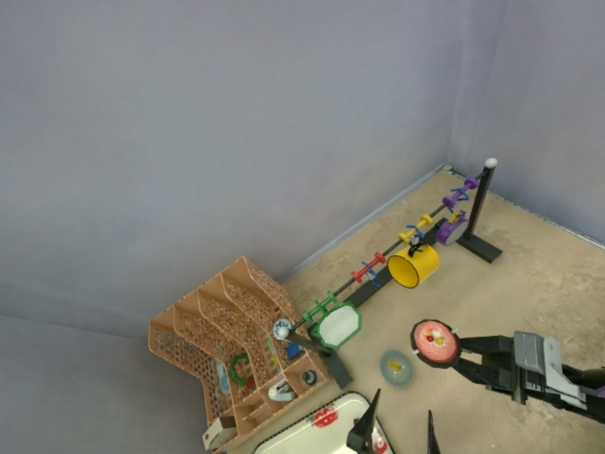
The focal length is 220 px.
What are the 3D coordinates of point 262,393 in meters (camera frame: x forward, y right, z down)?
(0.596, -0.107, 0.443)

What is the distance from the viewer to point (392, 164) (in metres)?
0.778

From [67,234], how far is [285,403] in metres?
0.672

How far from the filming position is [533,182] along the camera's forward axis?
0.640 metres

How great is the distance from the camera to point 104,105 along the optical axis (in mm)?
377

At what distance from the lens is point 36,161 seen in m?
0.382

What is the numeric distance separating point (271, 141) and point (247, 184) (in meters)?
0.126

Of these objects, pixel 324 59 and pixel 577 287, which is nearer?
pixel 324 59

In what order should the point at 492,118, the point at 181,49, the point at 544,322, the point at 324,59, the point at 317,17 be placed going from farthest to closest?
the point at 492,118
the point at 544,322
the point at 324,59
the point at 317,17
the point at 181,49

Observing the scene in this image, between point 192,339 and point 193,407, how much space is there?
0.694 feet

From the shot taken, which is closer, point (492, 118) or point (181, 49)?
point (181, 49)

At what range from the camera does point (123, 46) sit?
34.7cm

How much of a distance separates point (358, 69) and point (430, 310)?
25.64 inches

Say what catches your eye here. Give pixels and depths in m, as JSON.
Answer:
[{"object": "pink round sweet", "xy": [433, 339], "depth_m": 0.331}, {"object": "yellow mug", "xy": [407, 272], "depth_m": 0.593}, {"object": "swing", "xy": [348, 322], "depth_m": 0.538}, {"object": "purple octagonal ornament", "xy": [454, 231], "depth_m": 0.544}, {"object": "hanging rack", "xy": [483, 251], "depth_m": 0.636}, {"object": "clear globe ornament", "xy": [400, 363], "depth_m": 0.527}]

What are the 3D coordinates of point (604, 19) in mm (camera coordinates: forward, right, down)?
(385, 518, -356)

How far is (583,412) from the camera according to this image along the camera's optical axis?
0.290 m

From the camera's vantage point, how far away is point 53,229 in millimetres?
453

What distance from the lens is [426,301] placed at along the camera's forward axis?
0.642m
